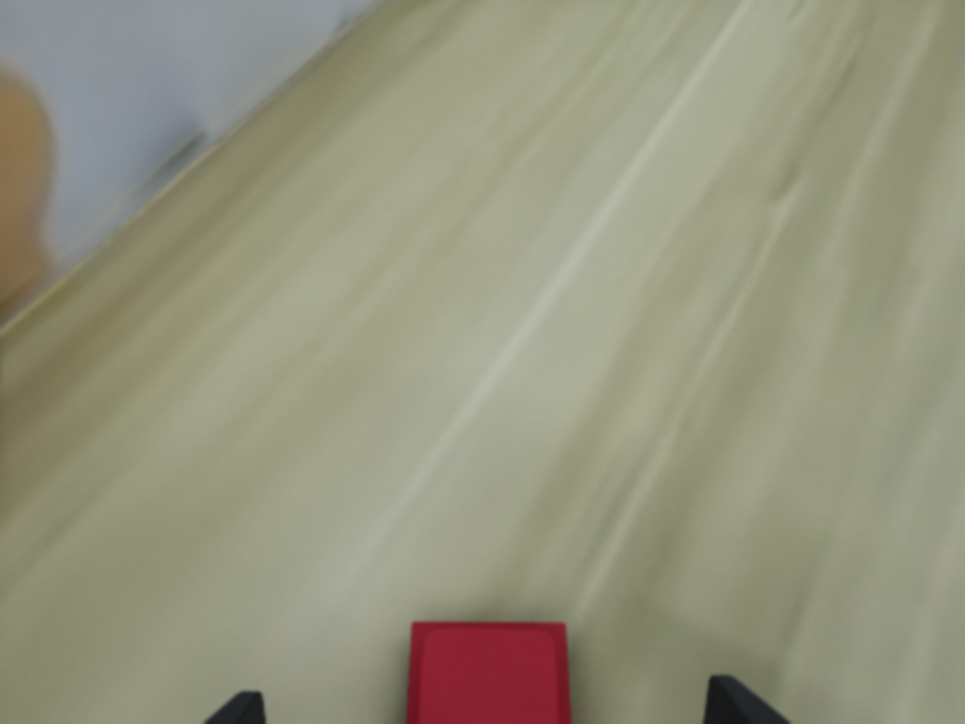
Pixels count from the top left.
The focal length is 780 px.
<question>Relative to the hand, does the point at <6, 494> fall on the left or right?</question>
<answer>Confirmed: left.</answer>
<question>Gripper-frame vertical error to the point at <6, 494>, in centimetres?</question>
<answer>The gripper should go 1.2 centimetres down.</answer>
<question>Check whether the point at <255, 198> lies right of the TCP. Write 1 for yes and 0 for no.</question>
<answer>0</answer>
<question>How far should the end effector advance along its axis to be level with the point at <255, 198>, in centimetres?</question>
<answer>The point at <255, 198>: 16.3 centimetres.</answer>
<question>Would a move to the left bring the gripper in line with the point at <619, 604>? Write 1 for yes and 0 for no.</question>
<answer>0</answer>
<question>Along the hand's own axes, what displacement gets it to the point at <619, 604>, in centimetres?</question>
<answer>Move 3.0 centimetres right, 2.7 centimetres down and 5.9 centimetres forward.</answer>
